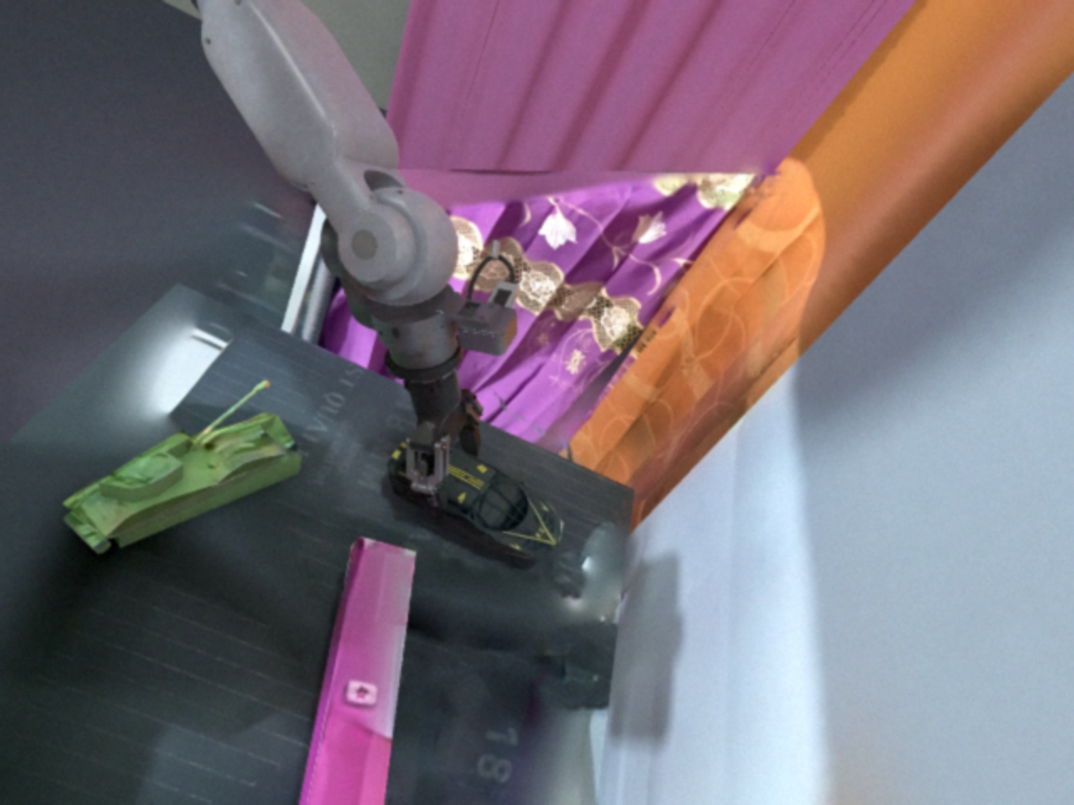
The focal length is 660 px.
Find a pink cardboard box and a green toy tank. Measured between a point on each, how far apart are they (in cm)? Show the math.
Pink cardboard box: pixel (333, 765), depth: about 47.1 cm
Green toy tank: pixel (265, 445), depth: about 68.0 cm
Offset in the image plane: about 25.2 cm
Depth offset = 68.0 - 47.1 = 20.9 cm
Total distance = sqrt(offset in the image plane^2 + depth offset^2) = sqrt(25.2^2 + 20.9^2) = 32.7 cm
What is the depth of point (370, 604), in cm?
55.3
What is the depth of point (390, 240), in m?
0.496
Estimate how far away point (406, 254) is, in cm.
50.3
